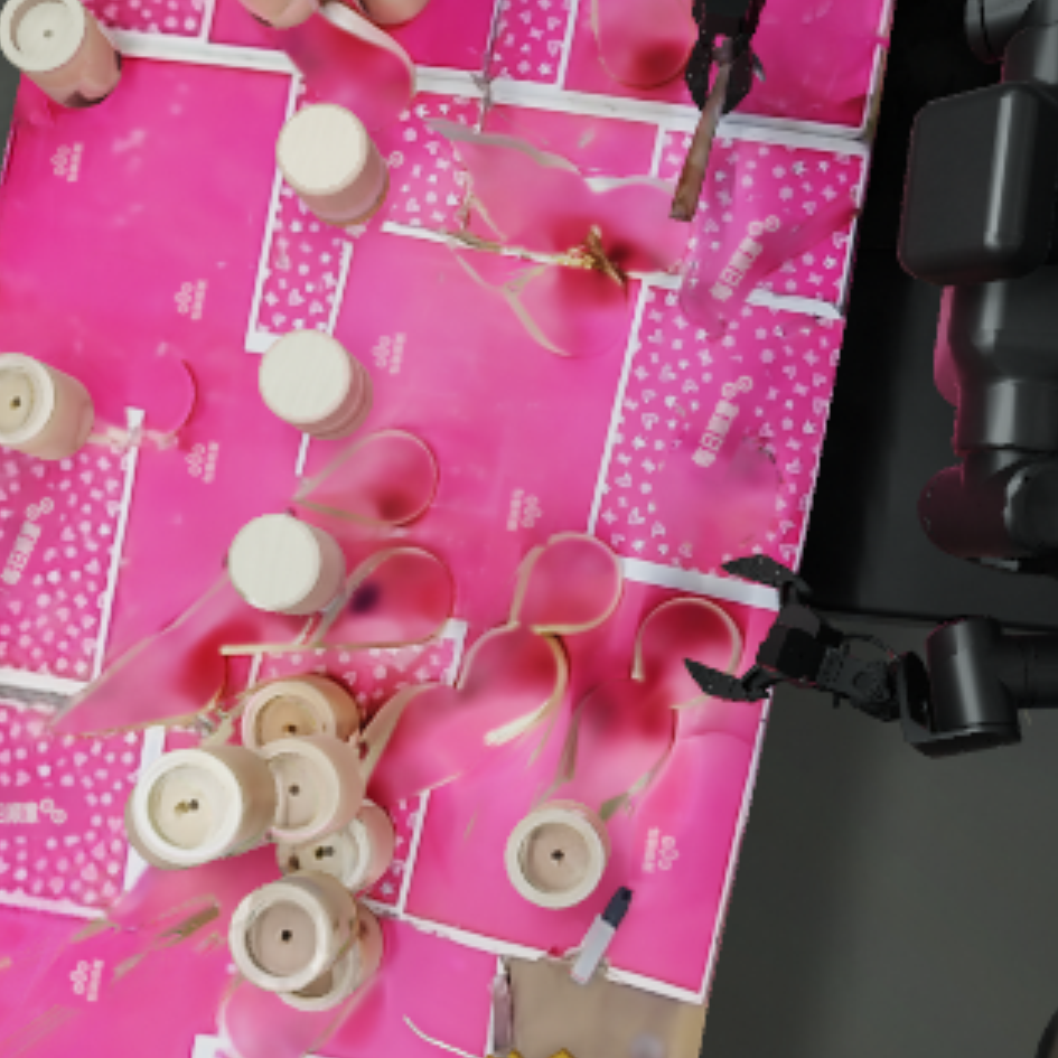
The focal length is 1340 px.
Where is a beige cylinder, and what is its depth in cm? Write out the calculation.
Position in the image: (552, 874)
Edge pixels: (519, 893), (597, 814)
Size in pixels = sqrt((597 - 519)^2 + (893 - 814)^2) = 111 px
Actual size: about 13.9 cm
Depth = focal length * actual size / size in pixels = 1340 * 13.9 / 111 = 167.8 cm
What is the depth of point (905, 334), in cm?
206.8
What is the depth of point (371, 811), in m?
1.758
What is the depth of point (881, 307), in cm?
207.6
